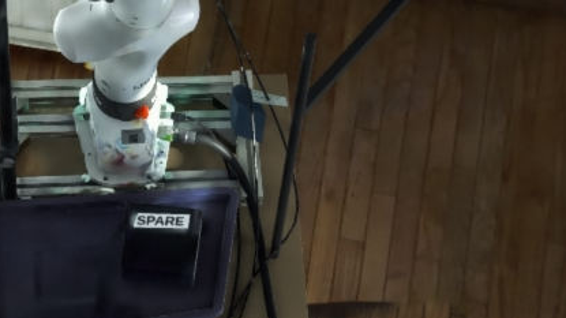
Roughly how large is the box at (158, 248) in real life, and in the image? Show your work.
Real size ≈ 13.9 cm
Opposite edges: (155, 283), (164, 204)
Apparent size = √((164 − 155)² + (283 − 204)²) = 80 px
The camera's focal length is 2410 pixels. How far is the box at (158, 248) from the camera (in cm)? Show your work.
Distance from the camera = focal length × real size ÷ apparent size = 2410 × 13.9 ÷ 80 = 418.7 cm
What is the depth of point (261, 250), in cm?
437.5
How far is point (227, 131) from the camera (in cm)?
446.9
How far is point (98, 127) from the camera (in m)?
4.36
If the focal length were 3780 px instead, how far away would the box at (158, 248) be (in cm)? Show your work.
Distance from the camera = focal length × real size ÷ apparent size = 3780 × 13.9 ÷ 80 = 656.8 cm
